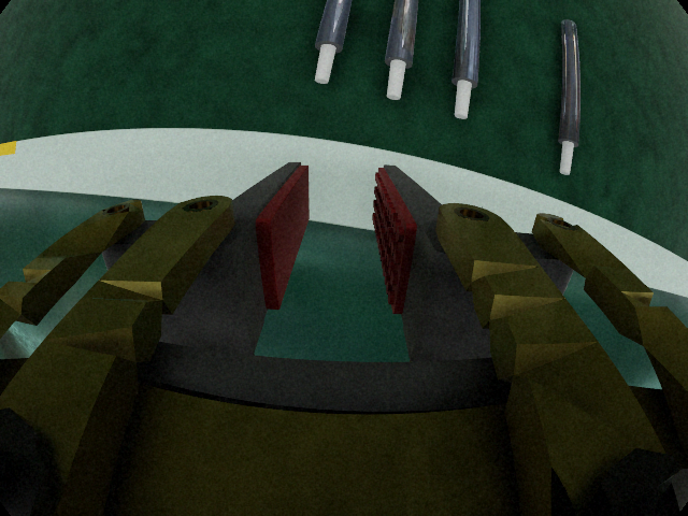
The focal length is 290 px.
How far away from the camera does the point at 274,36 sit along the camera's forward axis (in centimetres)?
13.9

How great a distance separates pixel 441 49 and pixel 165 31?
0.617ft

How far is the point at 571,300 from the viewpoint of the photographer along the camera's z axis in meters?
0.184

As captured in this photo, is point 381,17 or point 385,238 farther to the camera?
point 381,17

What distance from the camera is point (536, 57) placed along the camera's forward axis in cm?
14.2

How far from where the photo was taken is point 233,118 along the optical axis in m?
0.151

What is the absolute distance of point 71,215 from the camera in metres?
0.155

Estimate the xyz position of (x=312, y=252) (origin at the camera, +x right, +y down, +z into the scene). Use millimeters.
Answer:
(-18, -3, 168)

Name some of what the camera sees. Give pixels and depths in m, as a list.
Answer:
- clear tube [406, 19]: 0.127 m

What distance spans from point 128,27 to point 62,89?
0.081m

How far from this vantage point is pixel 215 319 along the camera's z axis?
4.7 cm

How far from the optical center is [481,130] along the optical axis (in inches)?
6.17

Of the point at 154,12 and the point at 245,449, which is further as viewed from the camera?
the point at 154,12

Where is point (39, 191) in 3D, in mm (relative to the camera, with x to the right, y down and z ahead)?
(-265, -57, 147)

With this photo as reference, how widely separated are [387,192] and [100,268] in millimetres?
217

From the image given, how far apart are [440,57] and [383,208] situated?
0.450 ft

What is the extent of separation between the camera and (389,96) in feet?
0.467

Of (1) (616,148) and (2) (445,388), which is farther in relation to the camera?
(1) (616,148)
